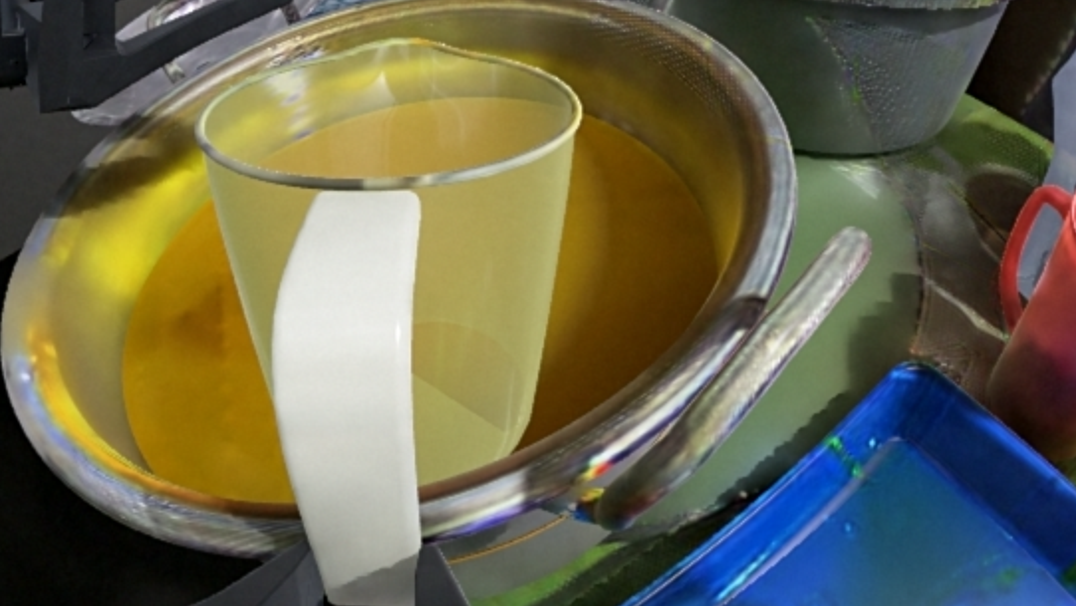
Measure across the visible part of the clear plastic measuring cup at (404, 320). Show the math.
Actual size ≈ 7.2 cm
Edge pixels: (260, 359), (553, 280)
Apparent size = √((553 − 260)² + (359 − 280)²) = 303 px
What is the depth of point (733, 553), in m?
0.193
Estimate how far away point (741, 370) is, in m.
0.086
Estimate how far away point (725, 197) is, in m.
0.212
